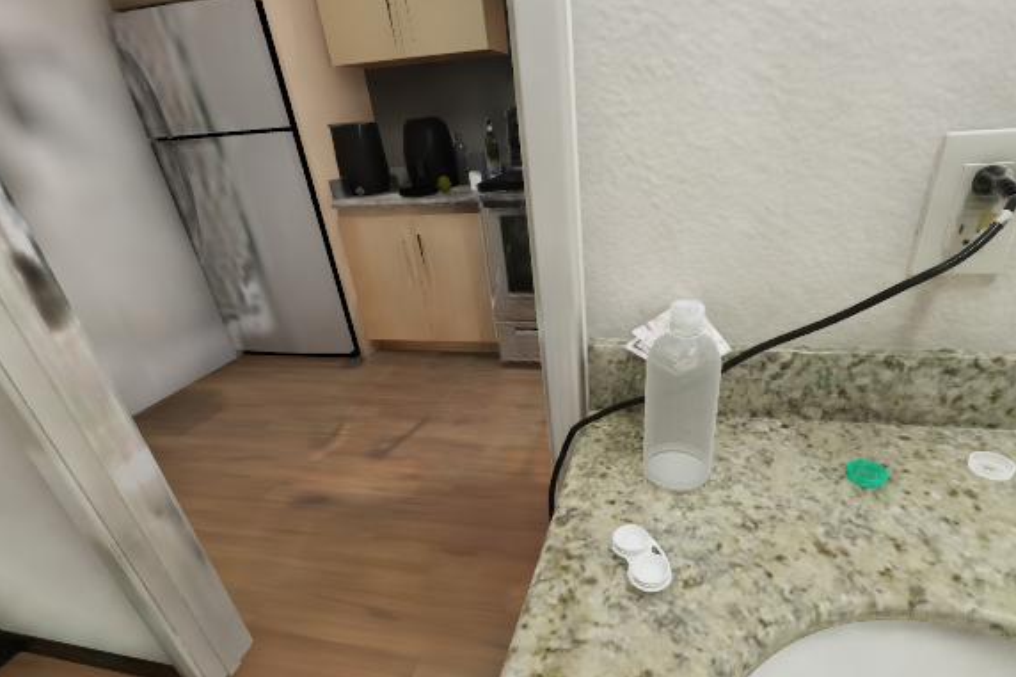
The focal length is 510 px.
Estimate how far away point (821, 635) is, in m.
0.352
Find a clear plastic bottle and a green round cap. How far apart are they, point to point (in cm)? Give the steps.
Clear plastic bottle: at (681, 372), depth ≈ 39.5 cm
Green round cap: at (853, 471), depth ≈ 45.9 cm
Offset across the image ≈ 19.1 cm
Depth offset = 45.9 − 39.5 = 6.4 cm
Total distance = √(offset across the image² + depth offset²) = √(19.1² + 6.4²) = 20.1 cm
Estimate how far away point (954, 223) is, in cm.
43.3
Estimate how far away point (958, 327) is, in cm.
48.0
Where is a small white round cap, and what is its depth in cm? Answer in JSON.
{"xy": [1008, 466], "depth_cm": 44.8}
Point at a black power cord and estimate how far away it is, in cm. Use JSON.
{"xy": [992, 183], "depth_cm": 39.7}
